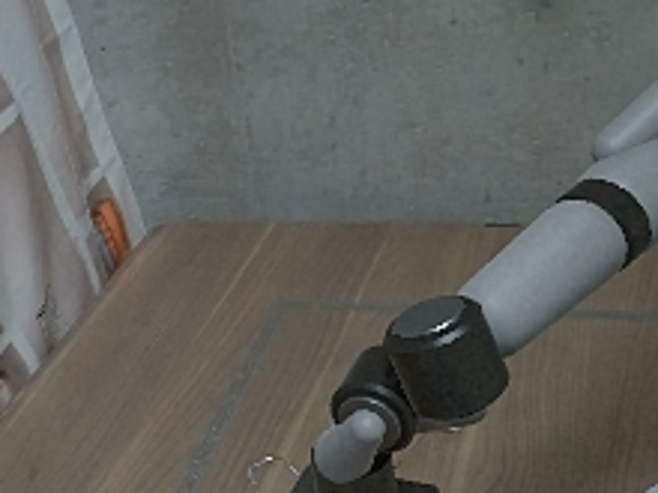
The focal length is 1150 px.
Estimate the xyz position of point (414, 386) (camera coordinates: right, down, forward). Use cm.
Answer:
(5.1, 8.7, 73.3)

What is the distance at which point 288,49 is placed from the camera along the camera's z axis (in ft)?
5.044

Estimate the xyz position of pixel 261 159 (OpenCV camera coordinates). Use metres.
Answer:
(-0.097, -0.121, 1.624)

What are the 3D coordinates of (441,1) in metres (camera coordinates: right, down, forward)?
(0.131, -0.299, 1.459)

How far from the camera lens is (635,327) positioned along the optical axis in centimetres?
132.4

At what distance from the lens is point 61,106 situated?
1.508m

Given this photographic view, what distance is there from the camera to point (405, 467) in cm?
114.3

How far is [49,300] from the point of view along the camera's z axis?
1.429m

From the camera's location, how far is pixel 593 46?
4.725 feet

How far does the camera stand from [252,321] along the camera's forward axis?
55.93 inches

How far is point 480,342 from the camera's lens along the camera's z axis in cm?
72.3

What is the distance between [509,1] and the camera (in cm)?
143.9
